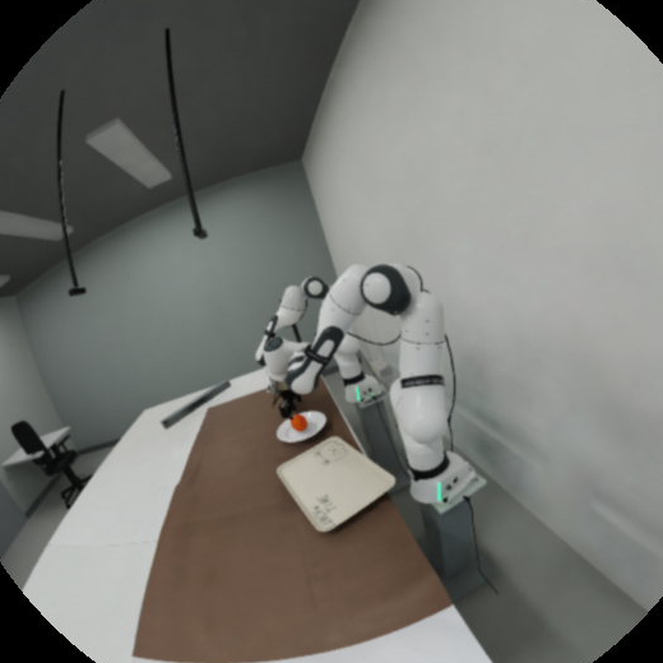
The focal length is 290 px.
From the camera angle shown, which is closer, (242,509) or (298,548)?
(298,548)

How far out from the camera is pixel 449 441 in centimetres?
180.8

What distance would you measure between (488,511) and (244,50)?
2.879 m

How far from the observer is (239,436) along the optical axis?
50.68 inches

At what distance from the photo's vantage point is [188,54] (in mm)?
867

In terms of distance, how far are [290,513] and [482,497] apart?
1149 millimetres

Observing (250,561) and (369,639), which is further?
(250,561)

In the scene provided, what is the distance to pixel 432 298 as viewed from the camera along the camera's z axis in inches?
24.62

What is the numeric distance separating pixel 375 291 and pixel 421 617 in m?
0.704

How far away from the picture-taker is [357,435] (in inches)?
89.30

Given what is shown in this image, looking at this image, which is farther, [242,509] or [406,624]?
[242,509]

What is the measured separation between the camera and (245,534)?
68.0 cm

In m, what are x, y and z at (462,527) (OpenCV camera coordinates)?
(0.470, 0.722, 0.801)

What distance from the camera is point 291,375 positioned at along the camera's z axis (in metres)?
0.818

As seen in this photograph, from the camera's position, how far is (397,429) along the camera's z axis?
2.178 m

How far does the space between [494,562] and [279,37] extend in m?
2.901

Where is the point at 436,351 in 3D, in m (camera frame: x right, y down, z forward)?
(0.244, 0.046, 0.634)
